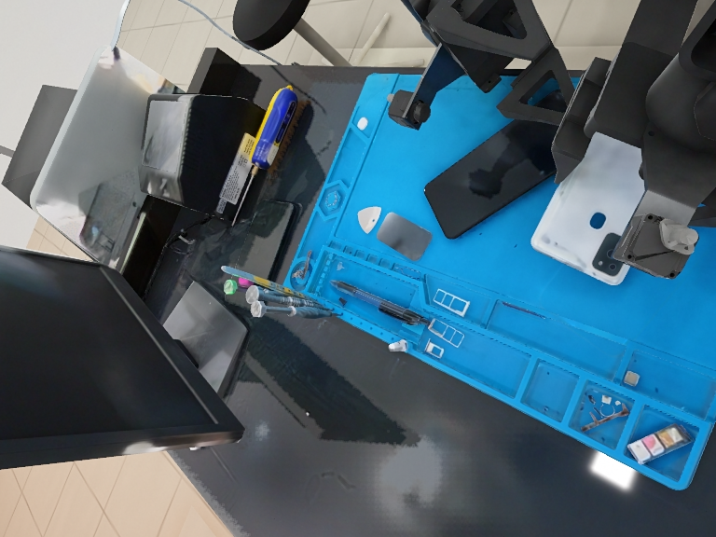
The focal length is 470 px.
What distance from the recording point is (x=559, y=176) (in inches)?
13.43

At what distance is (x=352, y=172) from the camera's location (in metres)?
0.59

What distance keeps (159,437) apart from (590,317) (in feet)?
1.28

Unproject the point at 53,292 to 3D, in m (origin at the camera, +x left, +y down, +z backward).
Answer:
(0.396, 0.031, -0.618)

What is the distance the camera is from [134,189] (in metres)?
0.78

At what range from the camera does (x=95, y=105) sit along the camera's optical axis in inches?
26.72

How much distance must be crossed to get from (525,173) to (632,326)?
0.16m

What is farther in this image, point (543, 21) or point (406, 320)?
point (543, 21)

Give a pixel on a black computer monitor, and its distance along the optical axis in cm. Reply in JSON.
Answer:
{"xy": [61, 337], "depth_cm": 52.5}

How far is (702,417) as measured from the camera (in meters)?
0.33

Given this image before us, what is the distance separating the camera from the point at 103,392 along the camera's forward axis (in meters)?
0.47

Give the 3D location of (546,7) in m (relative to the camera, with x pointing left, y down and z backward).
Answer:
(-0.544, -0.751, -1.368)

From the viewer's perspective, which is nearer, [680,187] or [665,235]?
[665,235]

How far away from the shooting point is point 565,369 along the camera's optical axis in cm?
38.5

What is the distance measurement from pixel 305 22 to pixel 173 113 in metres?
1.02

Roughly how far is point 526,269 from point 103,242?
25.79 inches

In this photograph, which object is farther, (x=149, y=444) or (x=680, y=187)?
(x=149, y=444)

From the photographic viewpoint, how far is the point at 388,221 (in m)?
0.54
